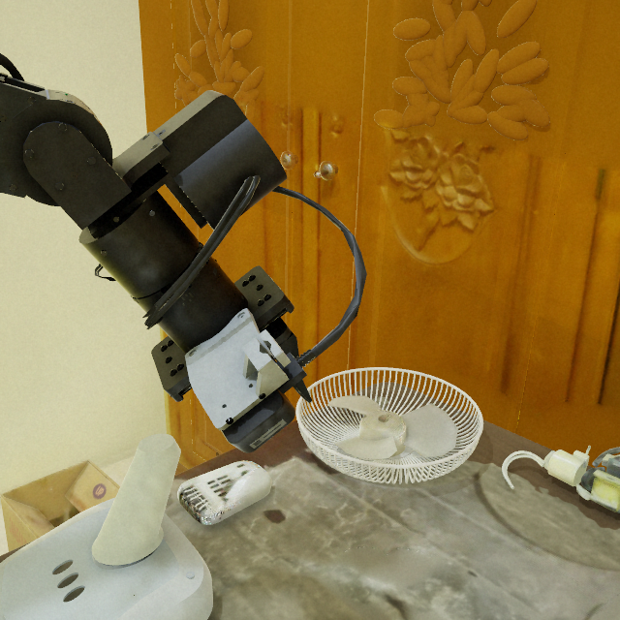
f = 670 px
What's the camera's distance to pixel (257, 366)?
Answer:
Estimated at 0.374 m.
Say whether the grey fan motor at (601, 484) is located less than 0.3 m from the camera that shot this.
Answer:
no
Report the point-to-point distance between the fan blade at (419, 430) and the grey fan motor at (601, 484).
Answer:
Close to 0.191 m.
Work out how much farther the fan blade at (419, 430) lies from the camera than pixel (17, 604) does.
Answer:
Depth difference is 0.231 m.
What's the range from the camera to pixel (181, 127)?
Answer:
About 0.392 m from the camera.
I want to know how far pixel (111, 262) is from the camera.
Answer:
That's 0.404 m.
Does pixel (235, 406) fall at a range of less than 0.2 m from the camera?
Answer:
no
